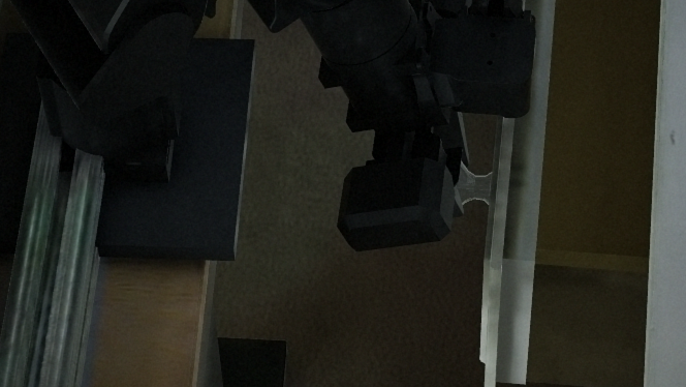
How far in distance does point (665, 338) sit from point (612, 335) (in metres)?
0.211

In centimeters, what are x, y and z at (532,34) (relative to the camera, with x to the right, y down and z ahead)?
(10.6, -8.9, 126.8)

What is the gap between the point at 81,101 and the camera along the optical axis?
1.125 metres

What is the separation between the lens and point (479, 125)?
88.53 inches

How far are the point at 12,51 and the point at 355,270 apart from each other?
0.924 m

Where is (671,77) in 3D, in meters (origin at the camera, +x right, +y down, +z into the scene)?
(0.173, -0.061, 1.191)

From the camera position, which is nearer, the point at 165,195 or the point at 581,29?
the point at 165,195

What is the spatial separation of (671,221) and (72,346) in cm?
30.6

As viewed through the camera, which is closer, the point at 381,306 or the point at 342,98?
the point at 381,306

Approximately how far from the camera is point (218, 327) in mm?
2123

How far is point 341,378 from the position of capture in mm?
2088

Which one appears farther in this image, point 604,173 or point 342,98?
point 342,98

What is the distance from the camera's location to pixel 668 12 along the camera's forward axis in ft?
3.989

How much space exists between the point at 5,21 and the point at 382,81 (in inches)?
8.70

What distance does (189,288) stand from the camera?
1.193m

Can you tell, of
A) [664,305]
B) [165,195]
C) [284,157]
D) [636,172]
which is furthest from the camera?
[284,157]

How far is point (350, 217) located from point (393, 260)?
906mm

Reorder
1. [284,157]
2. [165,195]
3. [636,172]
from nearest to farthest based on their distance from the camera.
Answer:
[165,195]
[636,172]
[284,157]

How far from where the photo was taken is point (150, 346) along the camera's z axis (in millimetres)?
1173

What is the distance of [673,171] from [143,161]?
0.277 meters

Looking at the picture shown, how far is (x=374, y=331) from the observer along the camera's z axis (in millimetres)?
2116

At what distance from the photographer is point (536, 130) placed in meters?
1.306

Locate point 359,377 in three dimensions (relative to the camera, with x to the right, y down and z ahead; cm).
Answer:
(1.5, 16.9, 208.8)
